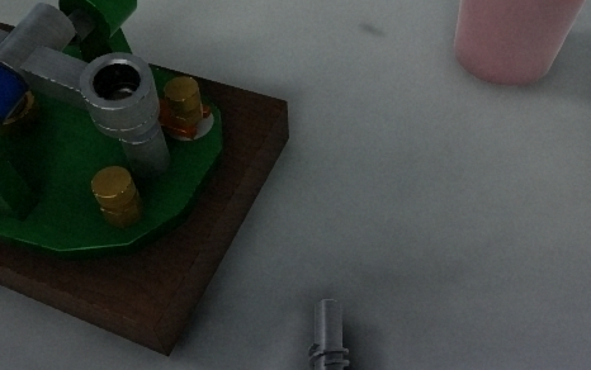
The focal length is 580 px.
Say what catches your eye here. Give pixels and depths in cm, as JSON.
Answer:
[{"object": "lever", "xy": [36, 63], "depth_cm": 19.9}]

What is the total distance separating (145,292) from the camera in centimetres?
20.8

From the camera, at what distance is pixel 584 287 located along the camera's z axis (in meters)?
0.236

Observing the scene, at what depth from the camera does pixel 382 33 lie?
0.334m

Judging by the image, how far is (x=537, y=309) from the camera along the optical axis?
23.1 cm

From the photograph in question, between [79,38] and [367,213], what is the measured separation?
0.141 m

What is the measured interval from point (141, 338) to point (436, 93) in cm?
19.0

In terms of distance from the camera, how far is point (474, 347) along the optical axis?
223mm

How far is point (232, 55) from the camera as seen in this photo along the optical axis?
1.071ft

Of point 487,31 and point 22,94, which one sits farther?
point 487,31

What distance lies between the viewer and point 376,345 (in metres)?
0.224

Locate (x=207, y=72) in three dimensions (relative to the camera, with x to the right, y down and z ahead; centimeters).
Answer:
(-4.9, -6.2, 31.8)

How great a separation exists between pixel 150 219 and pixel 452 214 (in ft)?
0.429

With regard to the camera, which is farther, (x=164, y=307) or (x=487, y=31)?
(x=487, y=31)

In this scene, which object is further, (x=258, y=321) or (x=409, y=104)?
(x=409, y=104)

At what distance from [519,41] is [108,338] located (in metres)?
0.228

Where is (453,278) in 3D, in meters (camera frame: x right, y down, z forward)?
(0.065, 0.038, 0.240)

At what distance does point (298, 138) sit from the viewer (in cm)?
28.8
